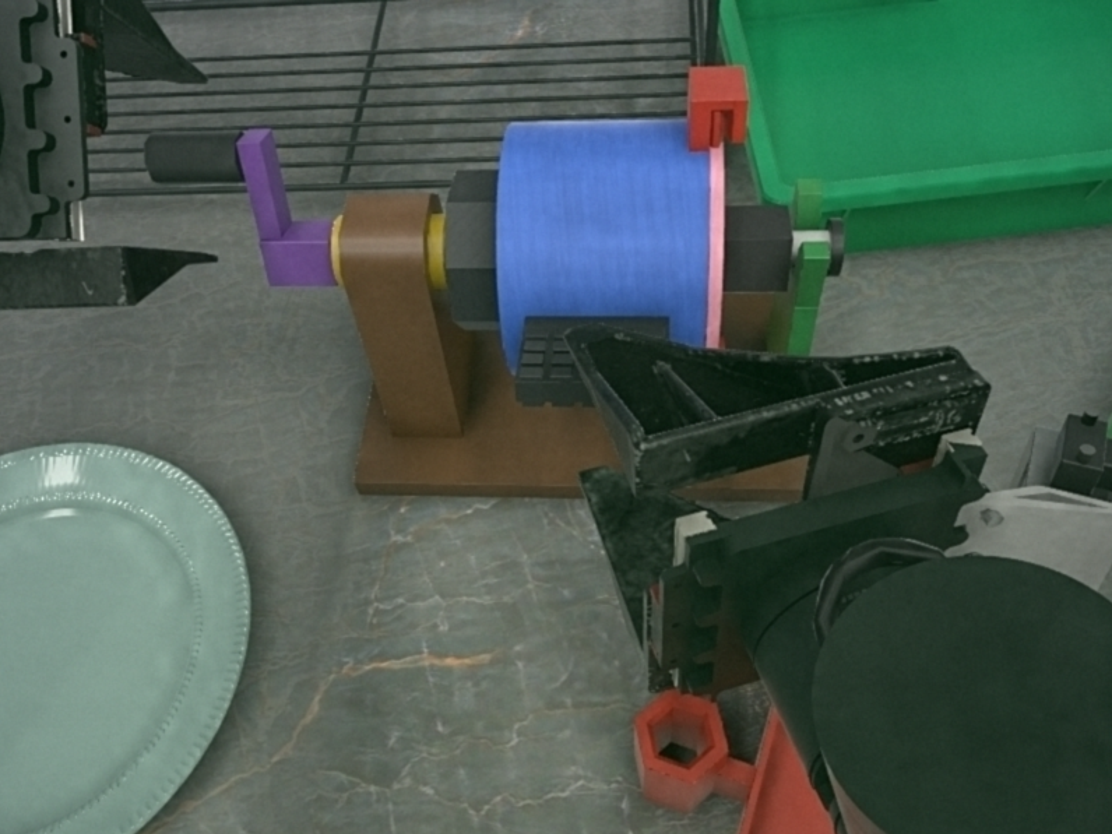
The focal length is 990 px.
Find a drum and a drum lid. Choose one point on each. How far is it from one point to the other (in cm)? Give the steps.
Drum: at (612, 203), depth: about 37.2 cm
Drum lid: at (759, 263), depth: about 40.7 cm
Offset in the image plane: about 6.5 cm
Depth offset = 40.7 - 37.2 = 3.5 cm
Straight-line distance = sqrt(offset in the image plane^2 + depth offset^2) = sqrt(6.5^2 + 3.5^2) = 7.4 cm
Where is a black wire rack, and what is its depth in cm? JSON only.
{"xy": [706, 48], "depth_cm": 49.9}
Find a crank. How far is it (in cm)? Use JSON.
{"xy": [176, 152], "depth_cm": 40.7}
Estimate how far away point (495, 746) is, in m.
0.43
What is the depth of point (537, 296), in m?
0.38
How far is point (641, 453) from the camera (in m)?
0.26
